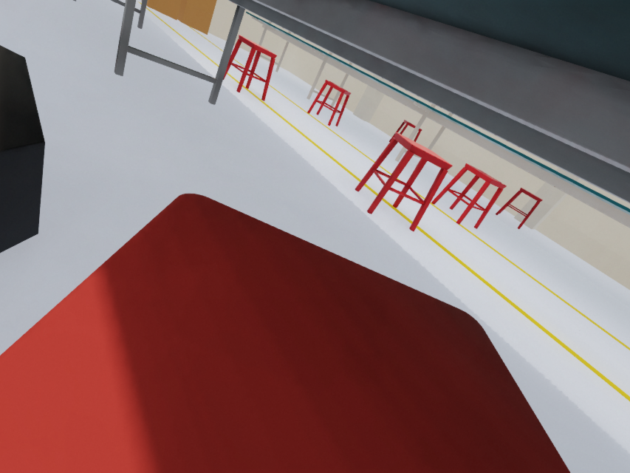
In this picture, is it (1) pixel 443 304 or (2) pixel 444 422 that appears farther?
(1) pixel 443 304

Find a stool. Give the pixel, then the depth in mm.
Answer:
(430, 156), 1793 mm

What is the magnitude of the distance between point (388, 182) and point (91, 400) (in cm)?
183.7

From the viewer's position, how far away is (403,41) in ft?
1.874

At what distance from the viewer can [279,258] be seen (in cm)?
23.8

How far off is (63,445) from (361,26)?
746 millimetres

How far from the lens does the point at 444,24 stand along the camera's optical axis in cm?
51.9

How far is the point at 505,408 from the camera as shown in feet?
0.711

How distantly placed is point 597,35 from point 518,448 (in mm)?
377

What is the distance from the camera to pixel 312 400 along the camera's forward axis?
15.2cm

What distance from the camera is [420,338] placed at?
238 millimetres

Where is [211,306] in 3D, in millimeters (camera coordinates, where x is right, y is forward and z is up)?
(-56, 170, -38)

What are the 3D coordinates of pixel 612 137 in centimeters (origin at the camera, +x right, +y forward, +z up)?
(35.0, 37.9, 11.6)

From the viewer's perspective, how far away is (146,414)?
115 millimetres

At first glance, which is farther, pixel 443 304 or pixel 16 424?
pixel 443 304

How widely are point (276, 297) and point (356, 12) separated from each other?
0.674 metres

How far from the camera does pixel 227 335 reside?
0.160m

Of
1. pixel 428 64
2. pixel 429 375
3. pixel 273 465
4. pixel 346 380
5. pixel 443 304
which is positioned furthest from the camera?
pixel 428 64
